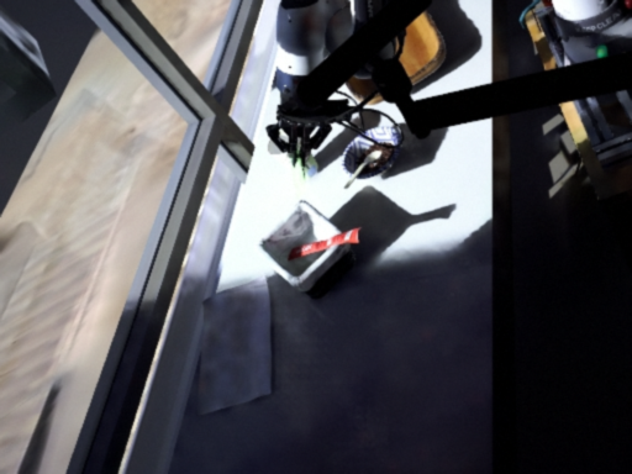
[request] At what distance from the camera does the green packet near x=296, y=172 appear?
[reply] approx. 4.6 ft
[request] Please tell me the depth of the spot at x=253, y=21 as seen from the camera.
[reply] approx. 7.3 ft
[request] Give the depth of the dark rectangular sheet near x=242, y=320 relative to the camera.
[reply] approx. 4.9 ft
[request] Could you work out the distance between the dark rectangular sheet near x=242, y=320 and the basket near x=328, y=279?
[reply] approx. 0.8 ft
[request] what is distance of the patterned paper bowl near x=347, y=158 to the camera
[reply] approx. 5.2 ft
